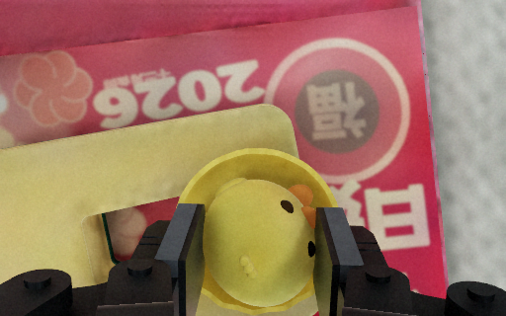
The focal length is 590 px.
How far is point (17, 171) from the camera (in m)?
0.183
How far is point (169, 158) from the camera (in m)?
0.182
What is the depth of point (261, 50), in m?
0.206
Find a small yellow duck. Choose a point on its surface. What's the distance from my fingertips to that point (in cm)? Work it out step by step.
Where the fingertips would meet: at (259, 248), depth ~ 15.6 cm
Small yellow duck: at (266, 252), depth ~ 14.6 cm
Forward = object depth - fingertip depth = 14.6 - 15.6 = -1.0 cm
Right of the fingertips ~ 0.2 cm
Down from the fingertips ~ -0.1 cm
Distance = sqrt(forward**2 + right**2 + down**2) = sqrt((-1.0)**2 + 0.2**2 + (-0.1)**2) = 1.0 cm
